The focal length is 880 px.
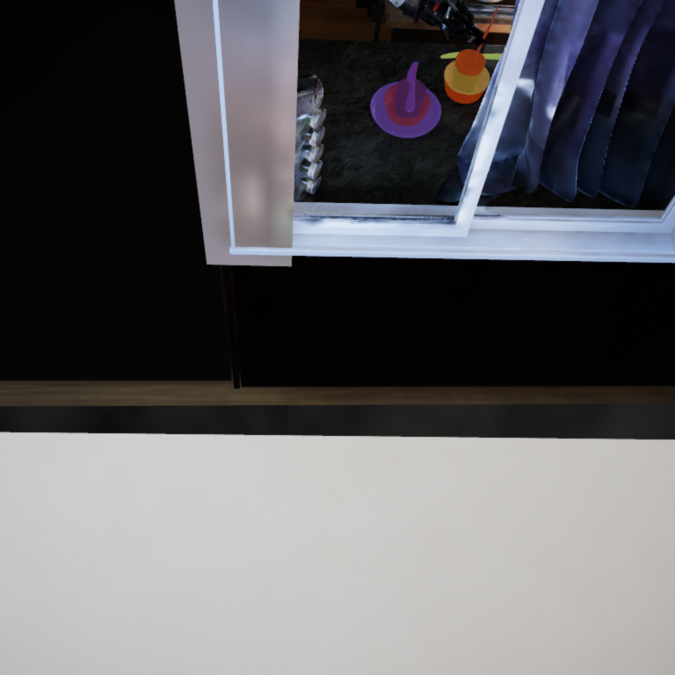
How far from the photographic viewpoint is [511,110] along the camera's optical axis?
1.933 meters

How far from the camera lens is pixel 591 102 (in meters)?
1.820

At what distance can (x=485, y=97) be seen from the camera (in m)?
1.859

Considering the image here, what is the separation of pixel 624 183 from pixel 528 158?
0.239 meters

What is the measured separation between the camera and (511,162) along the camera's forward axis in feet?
7.190

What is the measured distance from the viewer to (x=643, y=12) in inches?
65.02

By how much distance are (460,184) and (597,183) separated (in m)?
0.327

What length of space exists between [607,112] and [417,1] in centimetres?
53.5

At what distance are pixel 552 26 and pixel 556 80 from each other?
0.115m

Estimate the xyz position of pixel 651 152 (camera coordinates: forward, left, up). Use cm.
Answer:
(194.6, -69.8, 41.1)

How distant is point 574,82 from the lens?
1809 mm

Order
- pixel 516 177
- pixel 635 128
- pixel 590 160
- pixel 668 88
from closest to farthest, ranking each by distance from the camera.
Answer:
pixel 668 88, pixel 635 128, pixel 590 160, pixel 516 177

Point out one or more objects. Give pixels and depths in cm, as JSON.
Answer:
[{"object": "orange cup", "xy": [467, 68], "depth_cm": 230.3}]

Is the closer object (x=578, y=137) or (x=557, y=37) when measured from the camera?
(x=557, y=37)

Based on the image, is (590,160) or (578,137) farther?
(590,160)

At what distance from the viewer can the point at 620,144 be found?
197.8 centimetres

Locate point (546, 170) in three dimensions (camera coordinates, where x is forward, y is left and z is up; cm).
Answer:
(209.0, -49.8, 40.0)

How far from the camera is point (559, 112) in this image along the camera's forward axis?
1896mm
